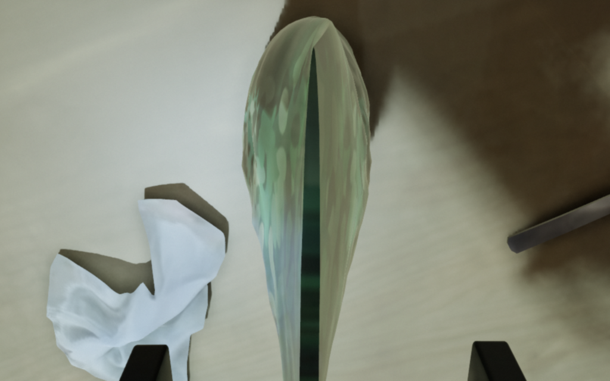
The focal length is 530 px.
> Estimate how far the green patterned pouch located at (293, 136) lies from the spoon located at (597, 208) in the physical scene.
Around 242 mm.
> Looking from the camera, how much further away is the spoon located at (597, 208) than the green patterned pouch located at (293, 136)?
Around 166 mm.
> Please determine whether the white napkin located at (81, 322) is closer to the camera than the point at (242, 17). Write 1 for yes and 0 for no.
0
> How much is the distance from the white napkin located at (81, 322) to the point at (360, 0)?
Around 259 mm.
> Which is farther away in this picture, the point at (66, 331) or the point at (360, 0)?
The point at (66, 331).
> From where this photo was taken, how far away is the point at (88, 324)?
Around 336 mm.
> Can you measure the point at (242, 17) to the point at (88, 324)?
Around 214 mm.
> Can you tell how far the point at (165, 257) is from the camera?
Around 316 mm.
